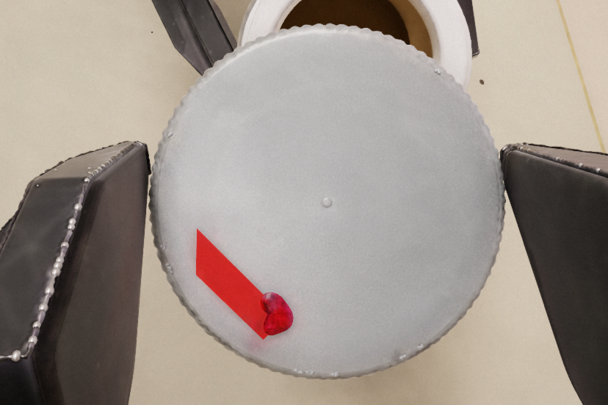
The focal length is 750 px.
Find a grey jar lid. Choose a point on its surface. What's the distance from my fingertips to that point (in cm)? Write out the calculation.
Where the fingertips would meet: pixel (320, 173), depth ≈ 10.9 cm
Grey jar lid: pixel (321, 232), depth ≈ 10.3 cm
Ahead = object depth - fingertip depth = 10.3 - 10.9 = -0.6 cm
Right of the fingertips ≈ 0.0 cm
Down from the fingertips ≈ 0.8 cm
Total distance = sqrt(ahead^2 + right^2 + down^2) = sqrt((-0.6)^2 + 0.0^2 + 0.8^2) = 1.0 cm
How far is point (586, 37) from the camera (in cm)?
37.3
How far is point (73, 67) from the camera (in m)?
0.275
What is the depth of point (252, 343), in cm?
10.3
